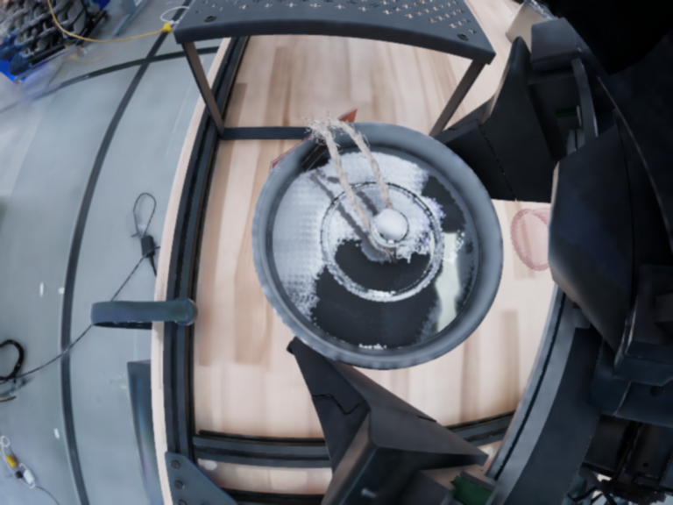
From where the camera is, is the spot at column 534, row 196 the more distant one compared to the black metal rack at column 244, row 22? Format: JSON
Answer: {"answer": false}
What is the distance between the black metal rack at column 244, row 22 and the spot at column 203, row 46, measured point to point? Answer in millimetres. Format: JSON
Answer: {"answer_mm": 1814}
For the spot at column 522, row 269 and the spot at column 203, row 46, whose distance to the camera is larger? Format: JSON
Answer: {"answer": "spot at column 203, row 46"}
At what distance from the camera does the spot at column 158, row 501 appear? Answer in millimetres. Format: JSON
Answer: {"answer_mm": 404}
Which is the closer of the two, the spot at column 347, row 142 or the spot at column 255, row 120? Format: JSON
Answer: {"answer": "spot at column 347, row 142"}
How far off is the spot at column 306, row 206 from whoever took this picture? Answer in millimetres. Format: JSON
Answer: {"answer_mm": 88}
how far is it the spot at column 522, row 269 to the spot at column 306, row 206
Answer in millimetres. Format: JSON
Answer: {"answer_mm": 262}
